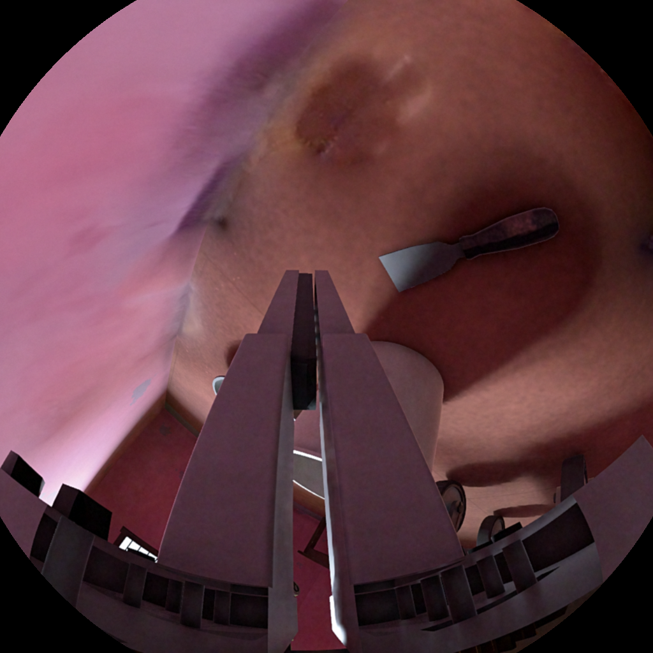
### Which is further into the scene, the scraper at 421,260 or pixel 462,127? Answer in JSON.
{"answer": "scraper at 421,260"}

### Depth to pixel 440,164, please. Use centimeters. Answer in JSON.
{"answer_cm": 19.1}

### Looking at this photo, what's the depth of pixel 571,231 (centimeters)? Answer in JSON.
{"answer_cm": 15.9}

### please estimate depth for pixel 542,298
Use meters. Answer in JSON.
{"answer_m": 0.212}

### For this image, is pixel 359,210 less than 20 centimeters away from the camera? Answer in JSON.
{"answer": false}

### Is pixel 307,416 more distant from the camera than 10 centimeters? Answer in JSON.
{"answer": true}

